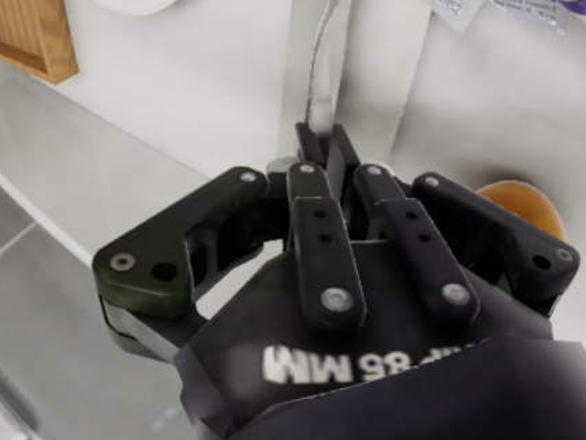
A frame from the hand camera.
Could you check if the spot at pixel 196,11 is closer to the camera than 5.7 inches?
No.
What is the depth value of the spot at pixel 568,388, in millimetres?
41 millimetres.
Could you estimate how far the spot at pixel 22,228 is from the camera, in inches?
10.0 inches.
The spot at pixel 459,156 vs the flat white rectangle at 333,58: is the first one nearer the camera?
No.
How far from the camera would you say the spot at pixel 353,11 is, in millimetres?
158 millimetres.
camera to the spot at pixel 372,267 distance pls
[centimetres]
9.6 centimetres.
